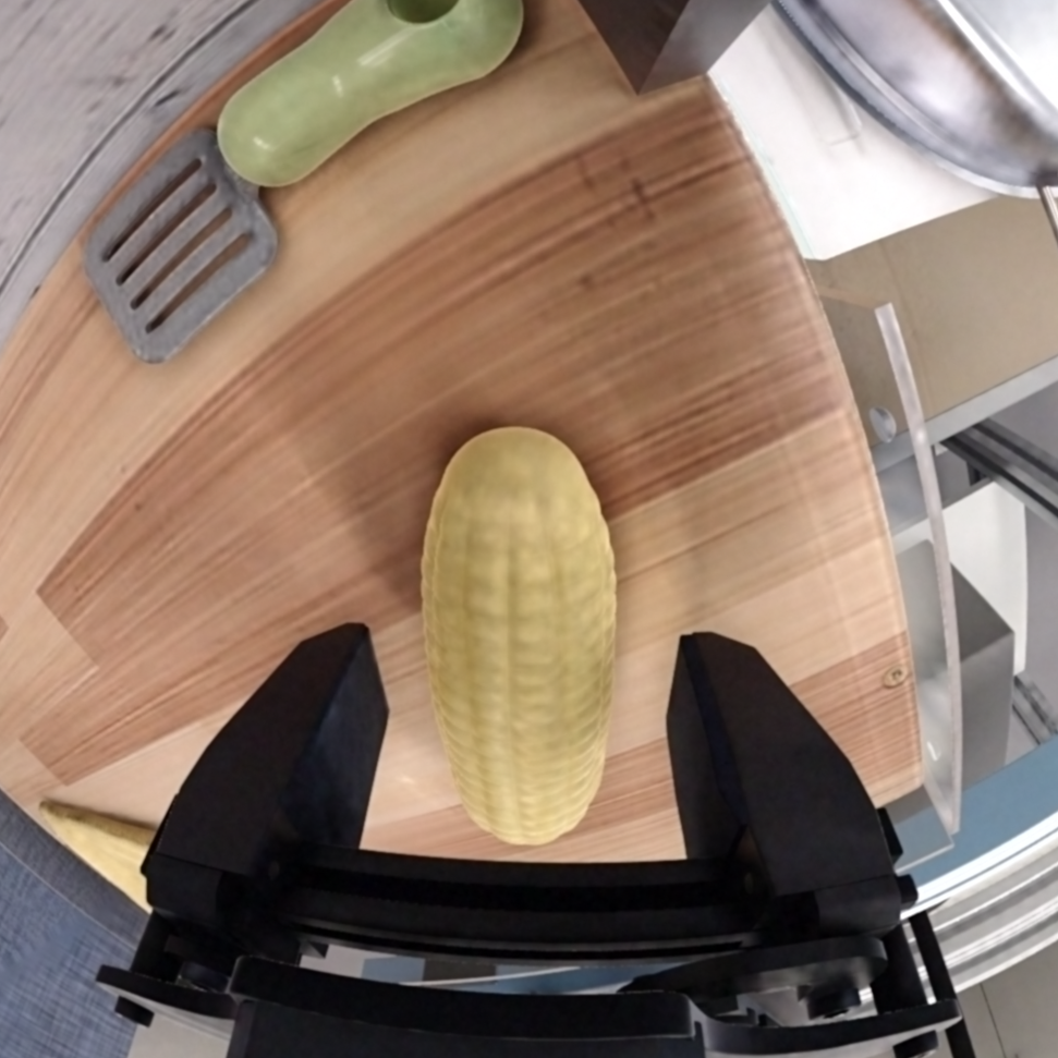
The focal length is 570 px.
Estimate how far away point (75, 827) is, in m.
0.174
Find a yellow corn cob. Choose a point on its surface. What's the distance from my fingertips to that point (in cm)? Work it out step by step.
Where the fingertips would meet: pixel (526, 690), depth ≈ 9.6 cm
Yellow corn cob: pixel (484, 551), depth ≈ 7.6 cm
Ahead = object depth - fingertip depth = 7.6 - 9.6 = -2.0 cm
Right of the fingertips ≈ -0.4 cm
Down from the fingertips ≈ -2.3 cm
Straight-line distance = √(ahead² + right² + down²) = √((-2.0)² + (-0.4)² + (-2.3)²) = 3.1 cm
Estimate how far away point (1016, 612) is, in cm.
54.4
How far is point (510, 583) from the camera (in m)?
0.077
